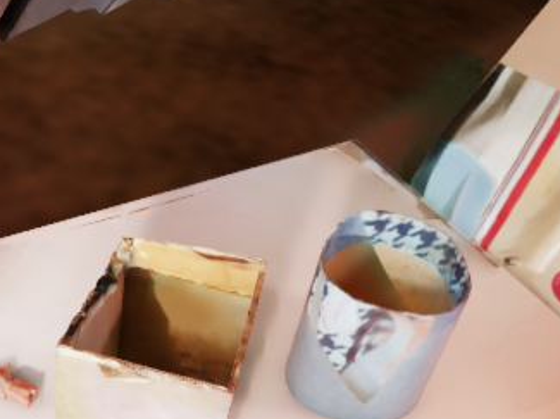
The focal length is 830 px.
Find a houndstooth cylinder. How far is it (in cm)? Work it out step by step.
Position in the image: (340, 368)
Endpoints: (306, 297), (445, 343)
Apparent span = √((445 - 306)² + (343 - 297)²) = 146 px
Actual span ≈ 11.1 cm
Distance from the camera = focal length · actual span / apparent span = 830 · 11.1 / 146 = 63.1 cm
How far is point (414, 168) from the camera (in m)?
2.249
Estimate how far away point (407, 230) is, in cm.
70.2
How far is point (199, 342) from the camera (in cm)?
65.3
